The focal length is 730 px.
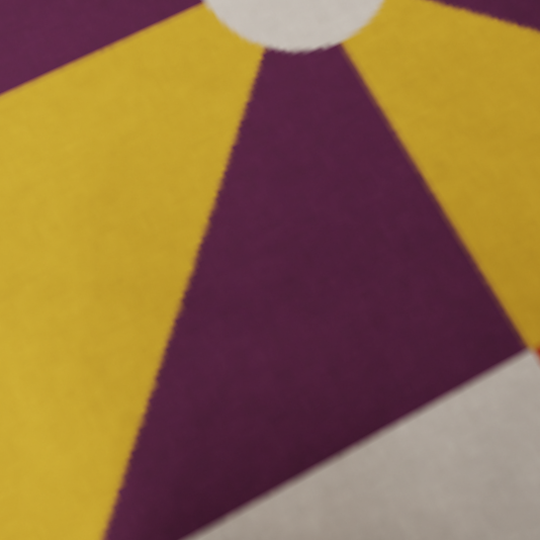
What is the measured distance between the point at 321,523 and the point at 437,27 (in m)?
0.104

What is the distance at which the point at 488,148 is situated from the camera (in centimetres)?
15.2

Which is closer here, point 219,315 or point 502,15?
point 219,315

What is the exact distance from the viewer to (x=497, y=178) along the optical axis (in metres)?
0.150

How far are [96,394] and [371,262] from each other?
5.9cm

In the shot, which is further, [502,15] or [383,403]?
[502,15]

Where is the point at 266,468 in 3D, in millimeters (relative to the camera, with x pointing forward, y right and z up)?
(133, -1, -37)

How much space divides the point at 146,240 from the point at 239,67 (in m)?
0.042

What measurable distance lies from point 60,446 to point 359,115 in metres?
0.088

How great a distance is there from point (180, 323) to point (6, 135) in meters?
0.052

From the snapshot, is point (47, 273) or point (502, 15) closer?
point (47, 273)

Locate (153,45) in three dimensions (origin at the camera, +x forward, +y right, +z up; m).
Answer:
(0.153, -0.024, 0.047)

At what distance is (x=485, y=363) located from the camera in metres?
0.141

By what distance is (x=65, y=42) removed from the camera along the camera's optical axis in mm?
152

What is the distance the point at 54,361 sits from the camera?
135mm

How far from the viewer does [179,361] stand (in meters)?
0.137

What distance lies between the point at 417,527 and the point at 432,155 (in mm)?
73

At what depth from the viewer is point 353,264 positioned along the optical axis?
5.66 inches

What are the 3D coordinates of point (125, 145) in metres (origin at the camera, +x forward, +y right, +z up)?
(0.147, -0.029, 0.025)

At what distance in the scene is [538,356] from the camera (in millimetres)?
142

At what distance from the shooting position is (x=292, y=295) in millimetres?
141
